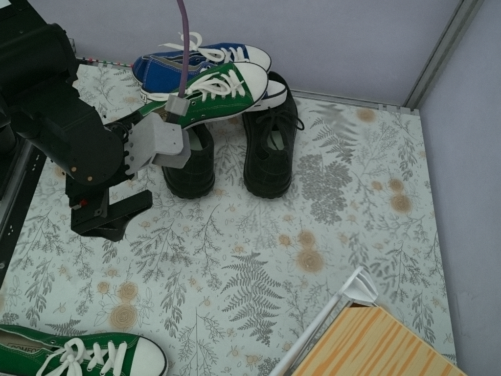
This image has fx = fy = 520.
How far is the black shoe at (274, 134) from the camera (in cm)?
98.8
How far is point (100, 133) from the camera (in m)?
0.482
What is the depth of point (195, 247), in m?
0.867
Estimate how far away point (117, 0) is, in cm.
100.3
